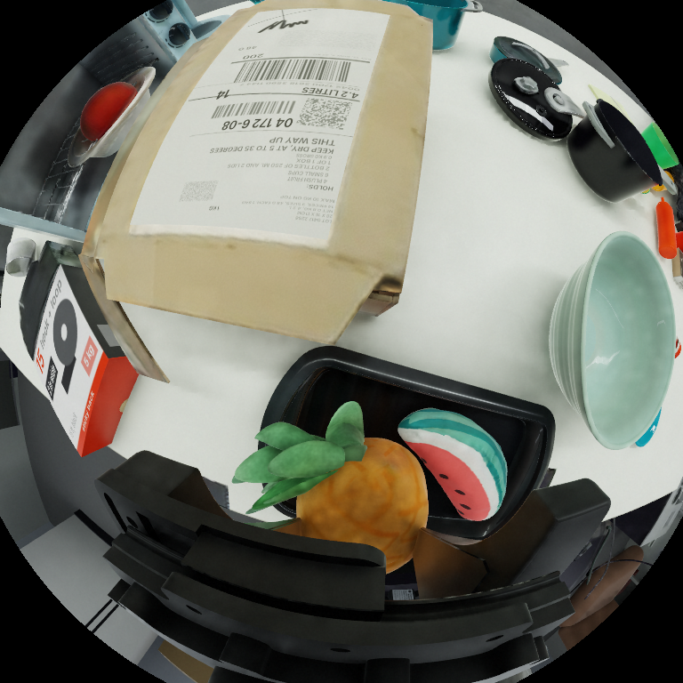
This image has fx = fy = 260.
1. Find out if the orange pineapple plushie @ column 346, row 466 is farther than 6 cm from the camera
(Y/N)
Y
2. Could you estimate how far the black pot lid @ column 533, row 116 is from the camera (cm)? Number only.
16.0
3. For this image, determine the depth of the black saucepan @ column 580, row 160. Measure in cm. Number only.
15.8
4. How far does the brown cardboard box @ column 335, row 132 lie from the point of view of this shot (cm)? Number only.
8.9
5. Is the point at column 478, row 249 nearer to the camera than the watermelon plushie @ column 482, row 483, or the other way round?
watermelon plushie @ column 482, row 483
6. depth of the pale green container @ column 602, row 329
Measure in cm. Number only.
17.4
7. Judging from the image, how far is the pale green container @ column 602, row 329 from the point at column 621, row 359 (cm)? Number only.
3.9
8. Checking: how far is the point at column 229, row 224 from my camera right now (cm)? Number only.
9.2
